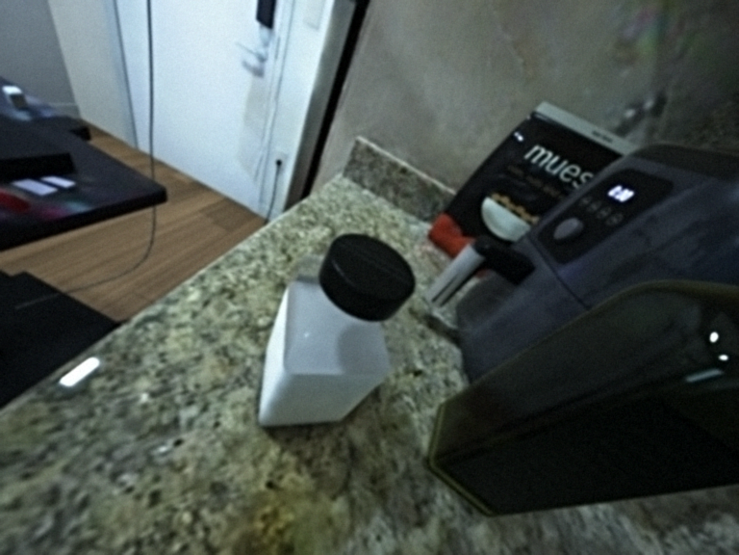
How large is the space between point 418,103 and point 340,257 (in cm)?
58.3

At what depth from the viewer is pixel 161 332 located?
0.696 feet

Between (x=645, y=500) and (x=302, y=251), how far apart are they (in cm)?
55.3

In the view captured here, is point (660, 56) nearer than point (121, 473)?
No

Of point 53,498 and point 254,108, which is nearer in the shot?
point 53,498

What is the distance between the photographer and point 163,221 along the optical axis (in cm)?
144.0

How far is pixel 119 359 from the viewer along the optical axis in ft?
0.615

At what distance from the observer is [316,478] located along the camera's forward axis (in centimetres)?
18.8

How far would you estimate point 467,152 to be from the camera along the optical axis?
58.1 centimetres

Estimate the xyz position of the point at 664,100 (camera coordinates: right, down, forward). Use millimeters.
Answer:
(561, -336, 462)

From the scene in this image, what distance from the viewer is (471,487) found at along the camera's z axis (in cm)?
20.3

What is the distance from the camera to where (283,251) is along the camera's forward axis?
35.0 cm

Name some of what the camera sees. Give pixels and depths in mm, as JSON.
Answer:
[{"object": "dark green bottle", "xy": [569, 427], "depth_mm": 139}]

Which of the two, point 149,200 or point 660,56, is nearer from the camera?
point 149,200

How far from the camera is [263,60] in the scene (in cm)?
131.2

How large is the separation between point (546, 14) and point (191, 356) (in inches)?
29.56

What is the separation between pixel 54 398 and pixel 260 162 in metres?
1.789

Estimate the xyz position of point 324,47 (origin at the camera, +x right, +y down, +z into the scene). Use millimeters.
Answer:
(-102, -524, 554)
